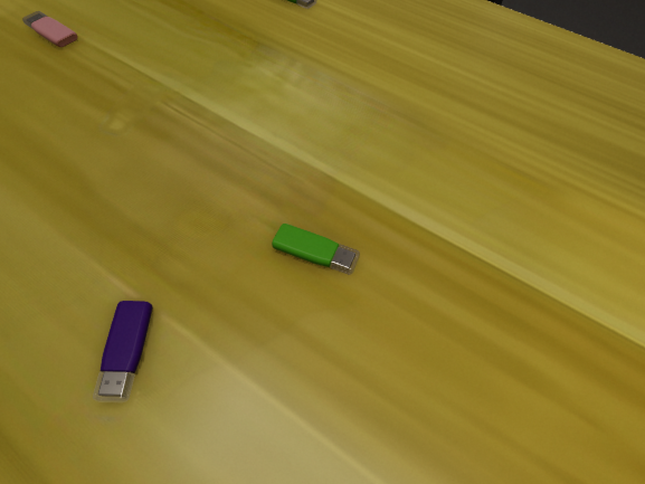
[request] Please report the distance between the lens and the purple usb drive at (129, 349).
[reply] about 22.2 centimetres
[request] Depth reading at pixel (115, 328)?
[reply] about 22.8 centimetres
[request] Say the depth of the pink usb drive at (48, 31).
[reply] about 37.2 centimetres
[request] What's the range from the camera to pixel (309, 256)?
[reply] about 25.6 centimetres
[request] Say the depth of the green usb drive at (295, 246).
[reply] about 25.9 centimetres
